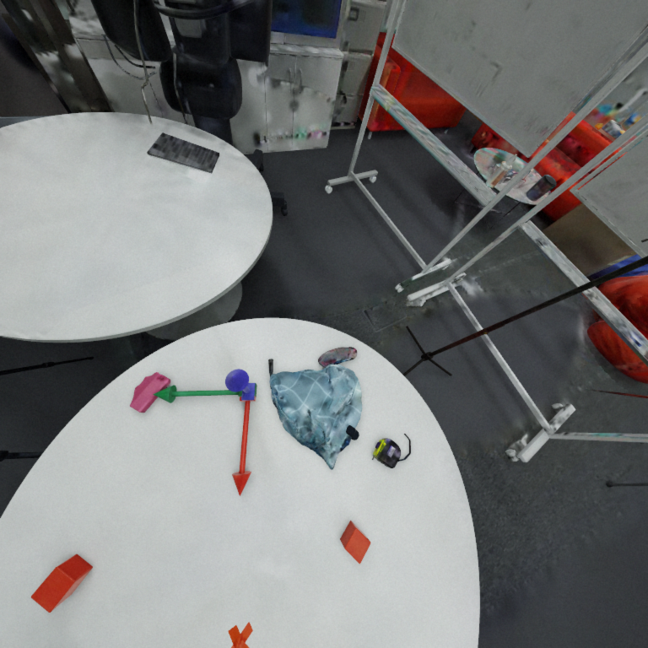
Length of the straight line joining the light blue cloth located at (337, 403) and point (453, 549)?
approximately 0.517 m
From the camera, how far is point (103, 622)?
approximately 0.454 m
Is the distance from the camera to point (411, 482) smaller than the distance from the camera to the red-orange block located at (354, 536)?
no
